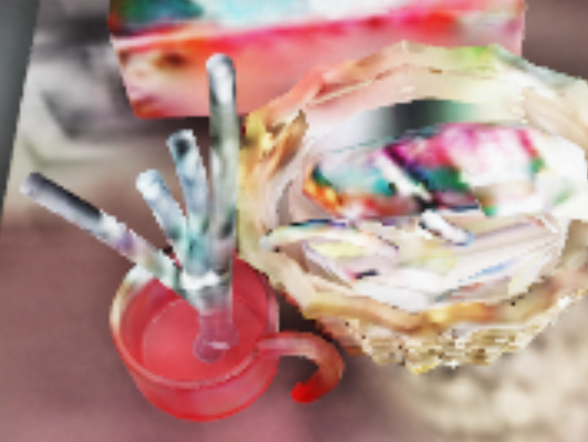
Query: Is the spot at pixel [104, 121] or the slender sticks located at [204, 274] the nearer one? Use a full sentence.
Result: Of the spot at pixel [104, 121] and the slender sticks located at [204, 274], the lower depth value goes to the slender sticks located at [204, 274].
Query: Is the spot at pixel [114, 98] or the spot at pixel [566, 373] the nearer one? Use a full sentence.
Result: Of the spot at pixel [114, 98] and the spot at pixel [566, 373], the lower depth value goes to the spot at pixel [566, 373].
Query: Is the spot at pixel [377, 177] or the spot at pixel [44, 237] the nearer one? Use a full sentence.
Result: Of the spot at pixel [377, 177] and the spot at pixel [44, 237], the lower depth value goes to the spot at pixel [377, 177].
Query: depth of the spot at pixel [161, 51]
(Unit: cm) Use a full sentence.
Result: As far as I can tell, the spot at pixel [161, 51] is 58.6 centimetres from the camera.
